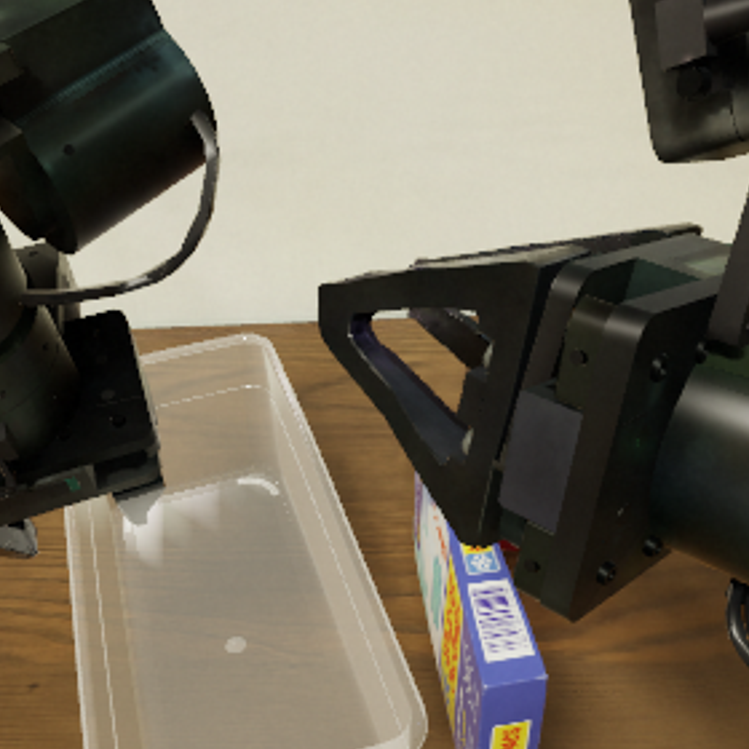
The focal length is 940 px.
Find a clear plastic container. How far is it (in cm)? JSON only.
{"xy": [319, 720], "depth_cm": 48.5}
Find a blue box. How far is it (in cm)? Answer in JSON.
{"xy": [496, 702], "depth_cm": 37.7}
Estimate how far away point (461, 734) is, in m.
0.44
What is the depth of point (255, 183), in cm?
71.3
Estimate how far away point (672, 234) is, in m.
0.22
